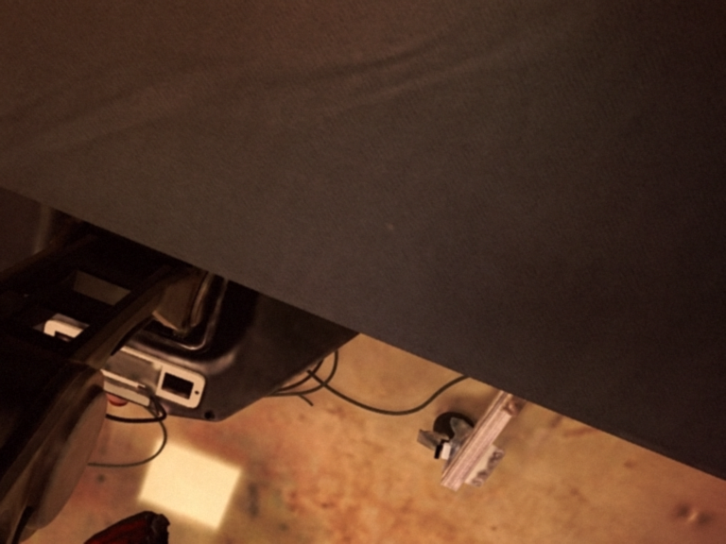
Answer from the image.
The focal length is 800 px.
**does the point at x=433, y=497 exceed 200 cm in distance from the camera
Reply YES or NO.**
NO

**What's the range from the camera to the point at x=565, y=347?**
The point at x=565, y=347 sits about 24.8 cm away.

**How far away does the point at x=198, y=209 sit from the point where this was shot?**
Maybe 24.5 cm.

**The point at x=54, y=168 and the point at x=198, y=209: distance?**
About 4.6 cm.

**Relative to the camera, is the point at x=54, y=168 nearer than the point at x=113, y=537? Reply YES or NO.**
NO

